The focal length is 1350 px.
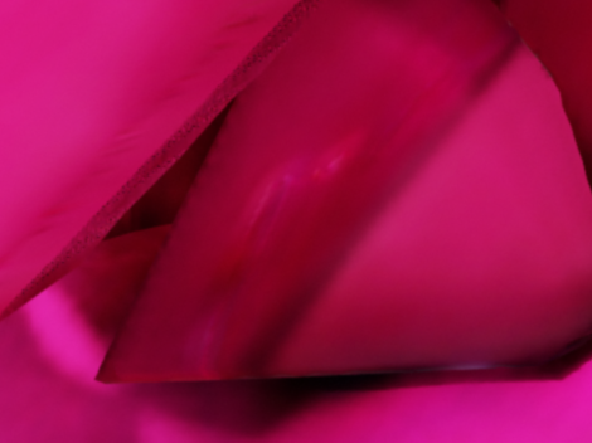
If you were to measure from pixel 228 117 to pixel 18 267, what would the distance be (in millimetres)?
109

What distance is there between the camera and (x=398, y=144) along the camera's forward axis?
23.4 cm

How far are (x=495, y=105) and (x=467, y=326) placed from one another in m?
0.048

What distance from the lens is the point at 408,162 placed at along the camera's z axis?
231 mm

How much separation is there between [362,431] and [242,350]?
0.028 meters

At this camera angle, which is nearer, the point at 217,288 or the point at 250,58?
the point at 250,58

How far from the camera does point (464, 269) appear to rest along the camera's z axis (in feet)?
0.711

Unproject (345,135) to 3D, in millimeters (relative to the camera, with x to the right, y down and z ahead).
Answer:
(9, -15, 237)

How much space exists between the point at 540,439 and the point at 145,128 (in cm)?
9.8

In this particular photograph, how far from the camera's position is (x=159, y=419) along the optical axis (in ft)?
0.746

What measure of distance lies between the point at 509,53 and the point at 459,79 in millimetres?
12

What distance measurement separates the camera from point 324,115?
242mm

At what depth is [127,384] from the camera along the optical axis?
233 millimetres

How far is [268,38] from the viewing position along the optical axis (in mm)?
171

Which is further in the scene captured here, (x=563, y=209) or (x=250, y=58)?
(x=563, y=209)

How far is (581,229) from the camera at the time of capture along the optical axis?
0.729ft

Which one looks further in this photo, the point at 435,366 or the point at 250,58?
the point at 435,366

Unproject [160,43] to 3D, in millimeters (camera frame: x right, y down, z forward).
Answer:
(-16, -20, 156)

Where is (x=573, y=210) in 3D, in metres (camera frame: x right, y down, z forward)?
(0.046, -0.002, 0.224)

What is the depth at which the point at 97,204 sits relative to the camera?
0.496 feet
